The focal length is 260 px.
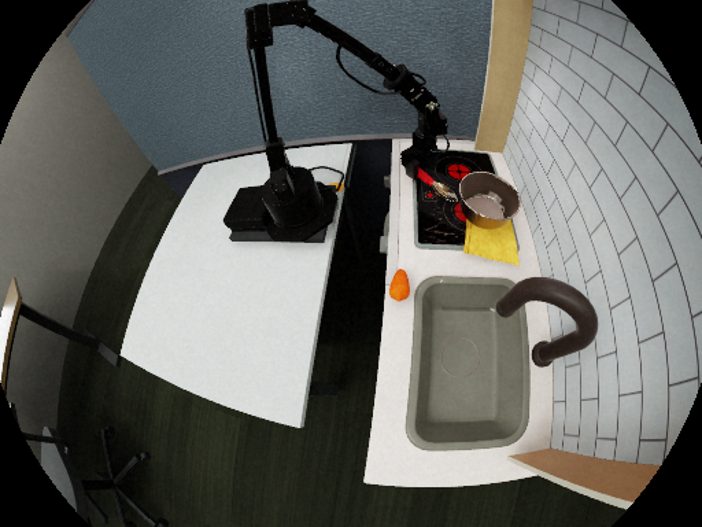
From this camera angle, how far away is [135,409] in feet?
2.698

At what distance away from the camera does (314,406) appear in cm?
78.6

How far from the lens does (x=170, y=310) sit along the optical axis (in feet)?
1.483

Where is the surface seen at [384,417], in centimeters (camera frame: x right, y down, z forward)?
(4.7, 21.5, 30.9)

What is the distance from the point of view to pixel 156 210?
1.527 m

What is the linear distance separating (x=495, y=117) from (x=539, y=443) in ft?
2.068

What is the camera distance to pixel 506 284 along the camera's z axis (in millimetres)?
367

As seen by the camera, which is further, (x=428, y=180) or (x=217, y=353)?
(x=428, y=180)

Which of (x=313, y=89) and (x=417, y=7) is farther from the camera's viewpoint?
(x=313, y=89)

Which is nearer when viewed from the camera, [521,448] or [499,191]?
[521,448]

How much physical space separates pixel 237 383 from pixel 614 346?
1.750 ft

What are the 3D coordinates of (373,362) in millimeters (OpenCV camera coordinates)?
(78, 344, 834)

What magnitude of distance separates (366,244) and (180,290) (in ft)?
2.476

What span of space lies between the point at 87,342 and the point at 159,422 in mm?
783

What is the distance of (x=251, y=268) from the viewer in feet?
1.534

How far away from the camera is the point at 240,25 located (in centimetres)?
34.1

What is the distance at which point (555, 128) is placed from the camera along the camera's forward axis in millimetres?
275
